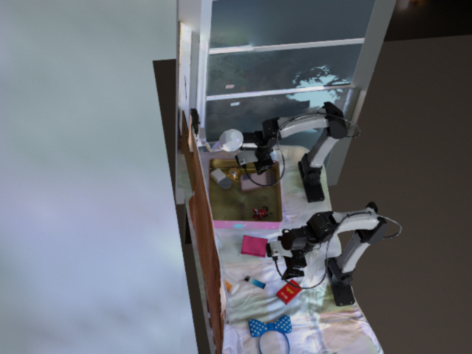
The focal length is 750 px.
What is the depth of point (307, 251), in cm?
239.6
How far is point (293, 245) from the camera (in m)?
2.31
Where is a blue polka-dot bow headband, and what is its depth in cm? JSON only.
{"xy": [255, 324], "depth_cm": 269.1}
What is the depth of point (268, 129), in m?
2.72
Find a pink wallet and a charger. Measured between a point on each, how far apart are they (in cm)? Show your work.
Pink wallet: pixel (258, 245), depth: about 285.7 cm
Charger: pixel (223, 181), depth: about 303.4 cm
Difference across the image: about 28.1 cm
Depth difference = 303.4 - 285.7 = 17.7 cm
Straight-line distance = sqrt(difference across the image^2 + depth difference^2) = sqrt(28.1^2 + 17.7^2) = 33.2 cm
